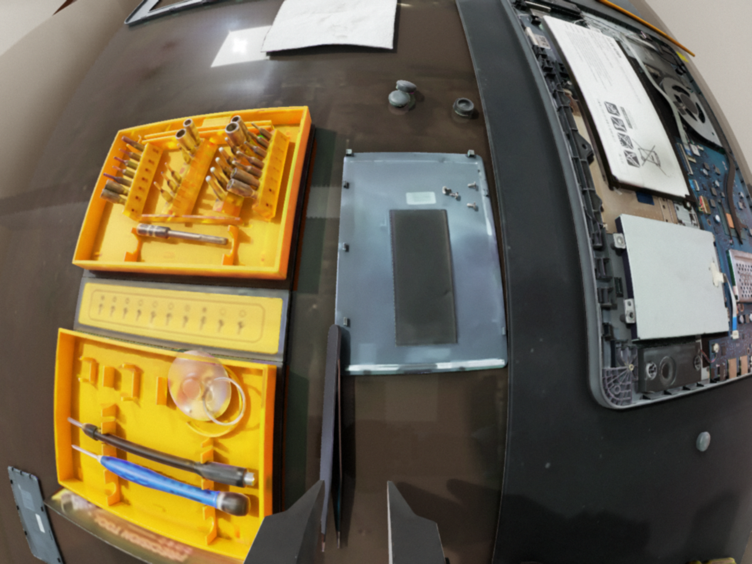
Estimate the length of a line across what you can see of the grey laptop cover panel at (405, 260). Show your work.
Real size ≈ 8.3 cm
Edge pixels: (337, 263), (498, 256)
Size in pixels = √((498 - 337)² + (263 - 256)²) = 161 px
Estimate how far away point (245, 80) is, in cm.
20.4
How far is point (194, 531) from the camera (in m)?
0.12
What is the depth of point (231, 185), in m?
0.14
